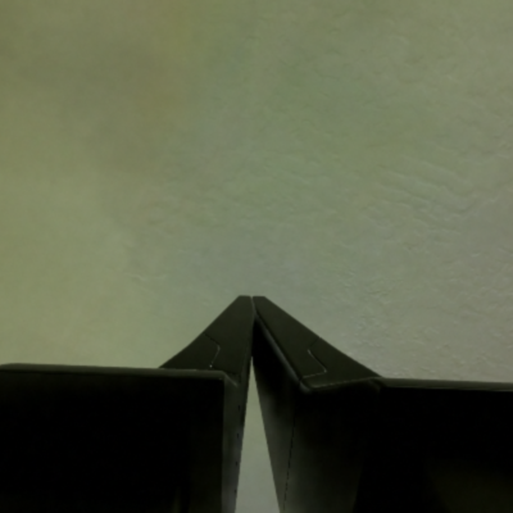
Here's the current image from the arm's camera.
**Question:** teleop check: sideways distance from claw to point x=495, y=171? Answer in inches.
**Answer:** Roughly 8.5 in to the right.

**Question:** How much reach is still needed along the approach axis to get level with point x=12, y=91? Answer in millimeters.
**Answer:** Around 231 mm to go.

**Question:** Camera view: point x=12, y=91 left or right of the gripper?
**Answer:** From what I can see, left.

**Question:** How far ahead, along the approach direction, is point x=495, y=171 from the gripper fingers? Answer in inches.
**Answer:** Estimated 7.6 in.

